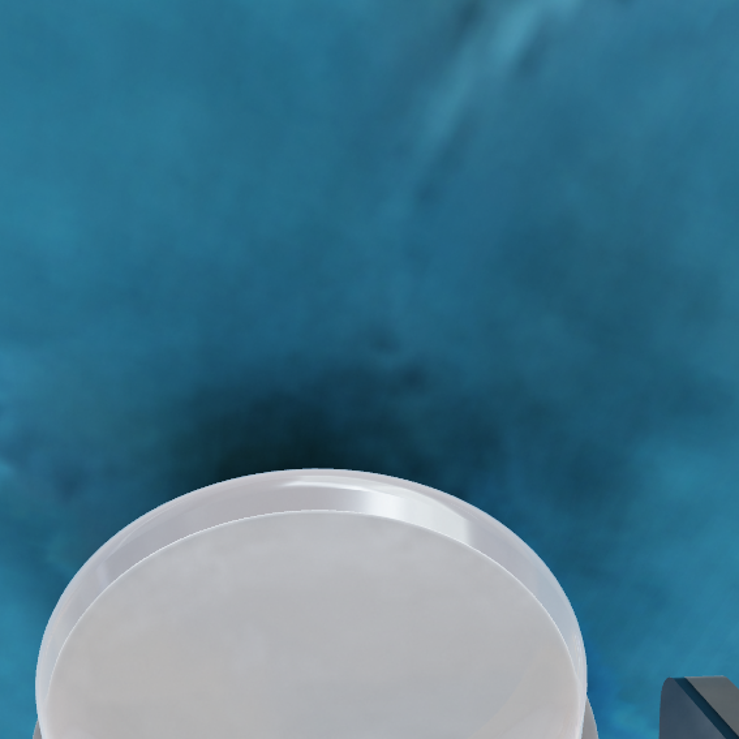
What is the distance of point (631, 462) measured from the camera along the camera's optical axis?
17.0cm

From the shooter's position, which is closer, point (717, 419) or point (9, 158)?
point (9, 158)

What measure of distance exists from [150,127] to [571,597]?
0.098 m

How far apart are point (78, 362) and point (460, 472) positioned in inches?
2.23

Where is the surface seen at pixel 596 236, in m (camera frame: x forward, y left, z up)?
(0.151, -0.029, 0.017)

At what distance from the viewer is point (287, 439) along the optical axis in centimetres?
16.3

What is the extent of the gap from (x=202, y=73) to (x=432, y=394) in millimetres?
53

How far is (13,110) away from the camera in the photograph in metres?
0.136

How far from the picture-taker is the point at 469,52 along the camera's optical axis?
0.451ft

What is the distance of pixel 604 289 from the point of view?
15.5cm

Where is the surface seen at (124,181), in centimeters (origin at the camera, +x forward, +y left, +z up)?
(14.1, 3.0, 2.3)

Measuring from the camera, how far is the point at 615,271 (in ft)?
0.504

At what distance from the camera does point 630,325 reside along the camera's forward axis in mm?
158

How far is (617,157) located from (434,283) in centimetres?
2.7

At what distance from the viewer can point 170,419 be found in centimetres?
15.9

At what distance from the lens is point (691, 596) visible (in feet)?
0.608

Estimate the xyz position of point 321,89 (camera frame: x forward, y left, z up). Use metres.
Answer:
(0.138, 0.006, 0.032)

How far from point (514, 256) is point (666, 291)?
0.071ft

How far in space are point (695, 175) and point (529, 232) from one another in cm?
2.1
